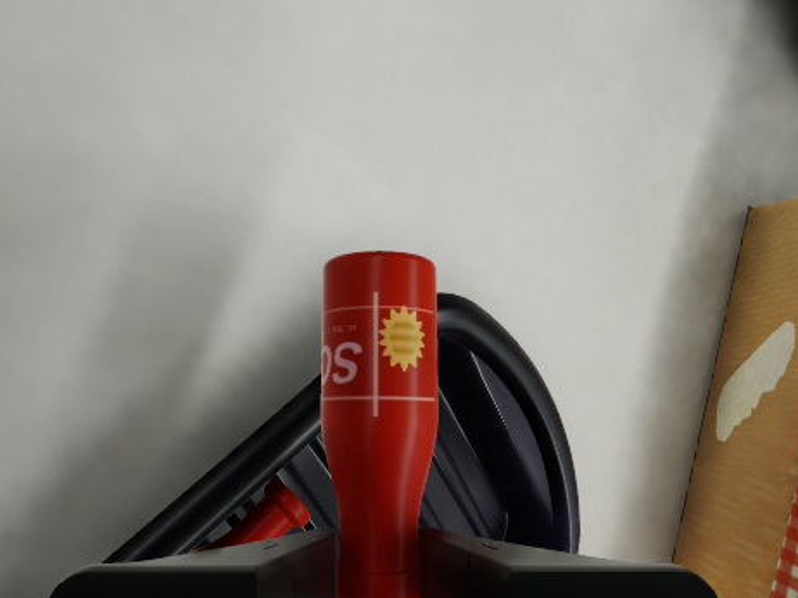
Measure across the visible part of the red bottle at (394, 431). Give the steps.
Physical size ~ 2.7 cm
Opposite edges: (321, 431), (437, 431)
Size in the image = 437 - 321 = 116 px
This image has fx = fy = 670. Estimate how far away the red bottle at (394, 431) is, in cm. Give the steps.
Distance = focal length * physical size / size in the image = 670 * 2.7 / 116 = 15.6 cm
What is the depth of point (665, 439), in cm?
35.1
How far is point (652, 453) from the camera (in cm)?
34.5
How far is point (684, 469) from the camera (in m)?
0.366
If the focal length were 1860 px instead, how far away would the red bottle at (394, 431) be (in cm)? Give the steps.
Distance = focal length * physical size / size in the image = 1860 * 2.7 / 116 = 43.3 cm
